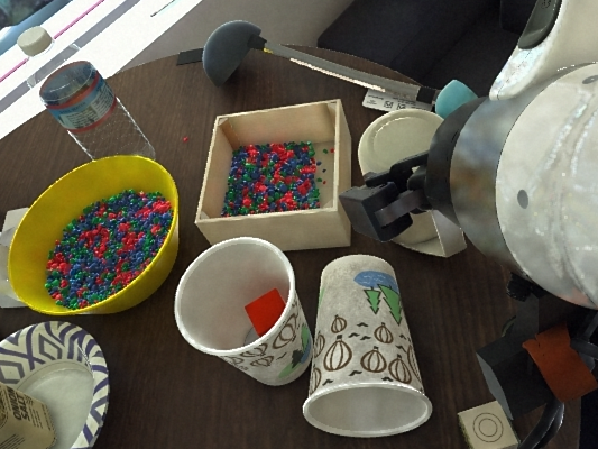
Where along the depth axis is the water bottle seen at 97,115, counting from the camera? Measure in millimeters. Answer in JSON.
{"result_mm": 550}
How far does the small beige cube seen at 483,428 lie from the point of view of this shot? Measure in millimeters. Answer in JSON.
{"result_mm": 388}
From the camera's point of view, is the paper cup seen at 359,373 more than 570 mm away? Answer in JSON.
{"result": false}
